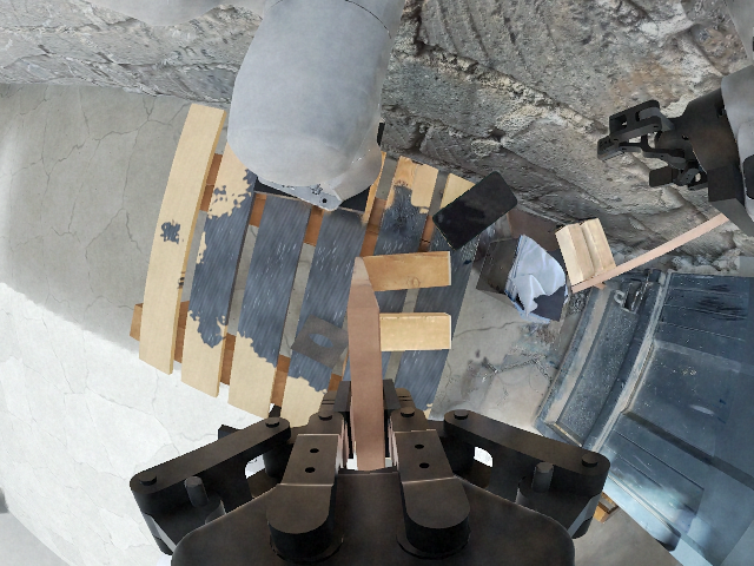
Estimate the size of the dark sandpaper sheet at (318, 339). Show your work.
Real size ≈ 8.9 cm
Edge pixels: (300, 331), (342, 351)
Apparent size = √((342 - 300)² + (351 - 331)²) = 47 px
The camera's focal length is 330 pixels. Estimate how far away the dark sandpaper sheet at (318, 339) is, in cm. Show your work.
Depth = focal length × real size / apparent size = 330 × 8.9 / 47 = 62.5 cm
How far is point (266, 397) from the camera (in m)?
0.604
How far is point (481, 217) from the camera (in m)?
0.590
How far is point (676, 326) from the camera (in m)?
0.603
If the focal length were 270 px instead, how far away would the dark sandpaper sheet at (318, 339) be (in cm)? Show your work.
Depth = focal length × real size / apparent size = 270 × 8.9 / 47 = 51.1 cm
